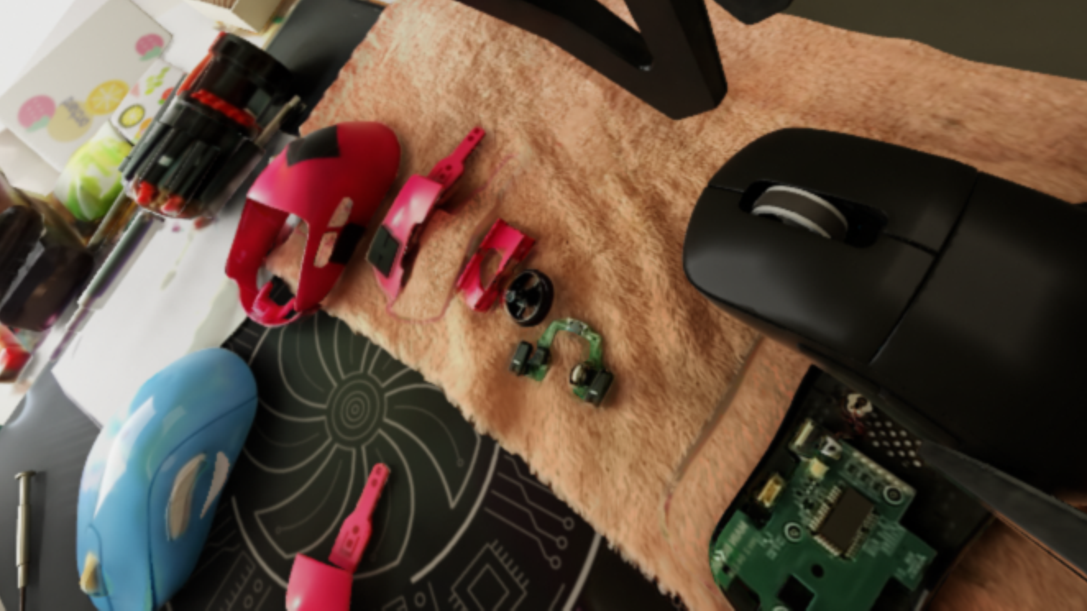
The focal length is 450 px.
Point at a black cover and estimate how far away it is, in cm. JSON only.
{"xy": [830, 165], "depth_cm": 11.6}
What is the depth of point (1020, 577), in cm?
13.0
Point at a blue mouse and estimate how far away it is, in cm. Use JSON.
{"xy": [123, 501], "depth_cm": 19.0}
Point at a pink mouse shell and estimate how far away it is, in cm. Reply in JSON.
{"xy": [314, 169], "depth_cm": 21.7}
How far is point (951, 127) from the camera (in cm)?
17.4
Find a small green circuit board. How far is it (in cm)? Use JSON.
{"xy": [595, 378], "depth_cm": 17.2}
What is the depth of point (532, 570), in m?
0.170
